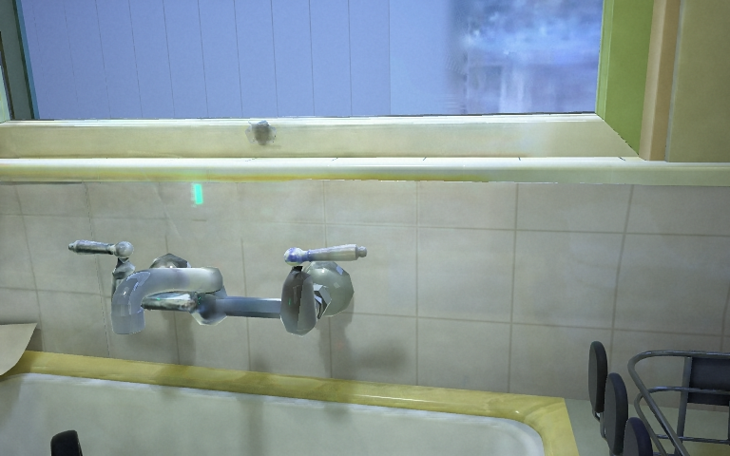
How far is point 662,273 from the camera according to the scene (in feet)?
1.937

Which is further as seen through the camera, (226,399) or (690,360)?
(226,399)

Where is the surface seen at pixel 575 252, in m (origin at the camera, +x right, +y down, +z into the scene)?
(0.230, 0.026, 0.604)

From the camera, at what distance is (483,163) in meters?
0.606

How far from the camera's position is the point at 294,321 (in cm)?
57.0

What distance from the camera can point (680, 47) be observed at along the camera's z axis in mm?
542

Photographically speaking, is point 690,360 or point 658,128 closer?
point 690,360

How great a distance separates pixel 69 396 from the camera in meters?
0.759

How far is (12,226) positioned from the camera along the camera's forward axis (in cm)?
76.1

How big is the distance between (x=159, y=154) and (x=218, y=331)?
0.827ft

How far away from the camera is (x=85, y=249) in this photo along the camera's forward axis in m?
0.629

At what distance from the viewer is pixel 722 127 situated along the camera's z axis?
551 mm

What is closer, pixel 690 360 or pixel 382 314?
pixel 690 360

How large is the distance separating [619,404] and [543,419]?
0.249 meters

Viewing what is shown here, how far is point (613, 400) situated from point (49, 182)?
705 millimetres

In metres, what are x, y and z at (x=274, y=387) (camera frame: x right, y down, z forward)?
(-0.115, 0.202, 0.702)

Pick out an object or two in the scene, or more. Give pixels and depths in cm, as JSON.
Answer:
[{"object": "dish rack", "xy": [695, 388], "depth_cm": 48.3}, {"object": "tap spout", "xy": [183, 279], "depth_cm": 53.3}, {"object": "tap lever", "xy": [330, 253], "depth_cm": 56.0}]

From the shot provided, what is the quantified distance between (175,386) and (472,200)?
0.454m
